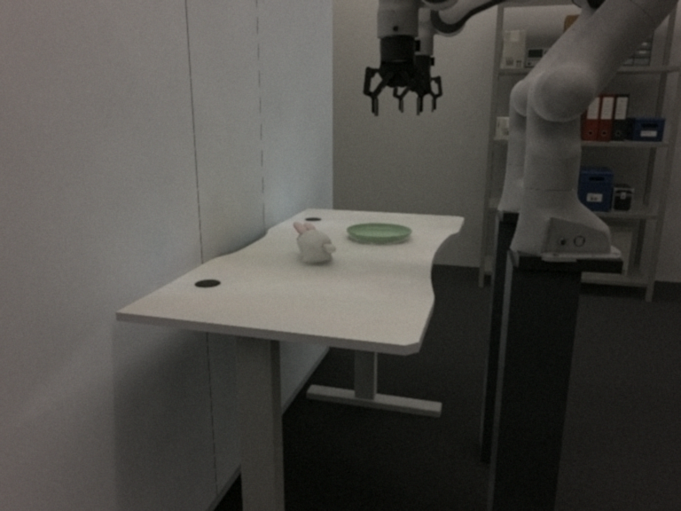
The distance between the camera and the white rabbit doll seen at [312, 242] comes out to 143 centimeters.
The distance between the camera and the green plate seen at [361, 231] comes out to 181 centimeters.
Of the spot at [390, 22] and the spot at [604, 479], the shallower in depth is the spot at [390, 22].
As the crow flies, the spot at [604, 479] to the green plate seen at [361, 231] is 111 centimeters.
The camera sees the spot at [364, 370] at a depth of 220 centimeters.
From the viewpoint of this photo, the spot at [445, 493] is 173 centimeters away.
